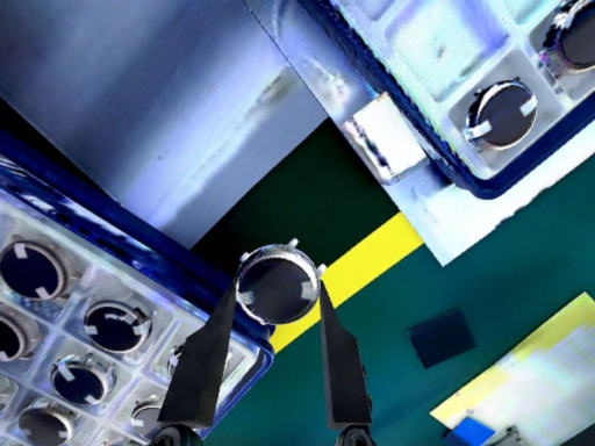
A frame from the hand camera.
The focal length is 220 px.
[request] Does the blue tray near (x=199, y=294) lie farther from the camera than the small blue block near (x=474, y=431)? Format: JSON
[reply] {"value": false}
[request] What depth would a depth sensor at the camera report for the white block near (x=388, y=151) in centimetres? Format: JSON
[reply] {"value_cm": 15.7}
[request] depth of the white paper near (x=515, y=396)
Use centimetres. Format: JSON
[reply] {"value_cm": 24.2}
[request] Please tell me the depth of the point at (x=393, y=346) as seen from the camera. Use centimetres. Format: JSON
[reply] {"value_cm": 22.9}
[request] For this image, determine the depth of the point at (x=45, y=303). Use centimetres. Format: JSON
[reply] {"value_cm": 16.3}
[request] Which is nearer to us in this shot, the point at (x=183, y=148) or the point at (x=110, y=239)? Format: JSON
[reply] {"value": "point at (x=110, y=239)"}
